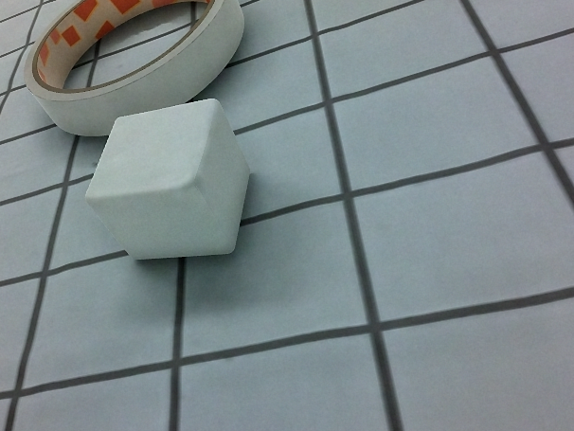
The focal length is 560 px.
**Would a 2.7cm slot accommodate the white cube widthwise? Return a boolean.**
False

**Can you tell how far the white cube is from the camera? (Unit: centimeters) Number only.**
14.3

